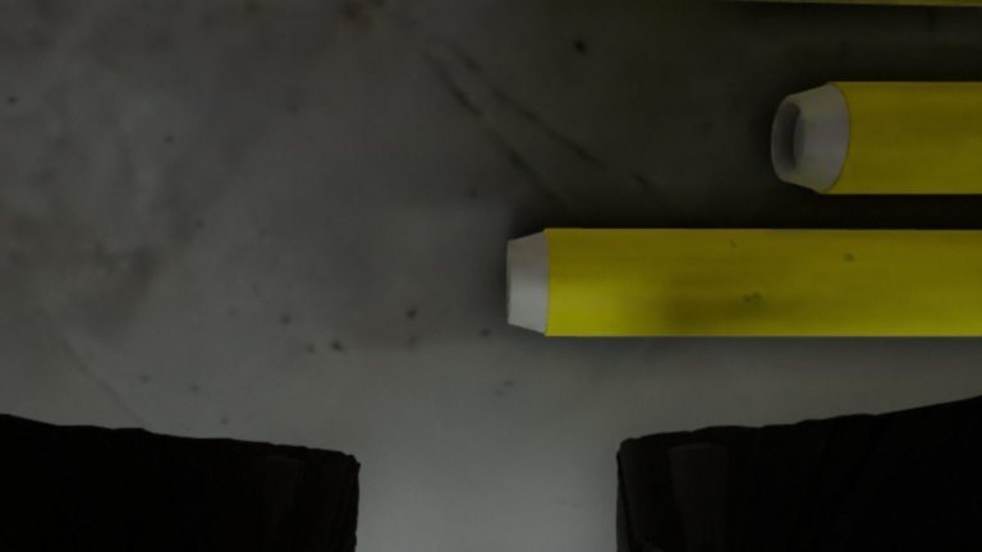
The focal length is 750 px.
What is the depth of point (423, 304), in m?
0.11
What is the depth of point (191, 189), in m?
0.11
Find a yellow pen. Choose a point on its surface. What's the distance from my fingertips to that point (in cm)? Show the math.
Where the fingertips would meet: at (483, 506), depth ≈ 8.5 cm
Yellow pen: at (872, 132), depth ≈ 9.6 cm
Forward = object depth − fingertip depth = 9.6 − 8.5 = 1.1 cm
Right of the fingertips ≈ 5.0 cm
Down from the fingertips ≈ -4.5 cm
Straight-line distance = √(forward² + right² + down²) = √(1.1² + 5.0² + (-4.5)²) = 6.8 cm
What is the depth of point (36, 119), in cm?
10.9
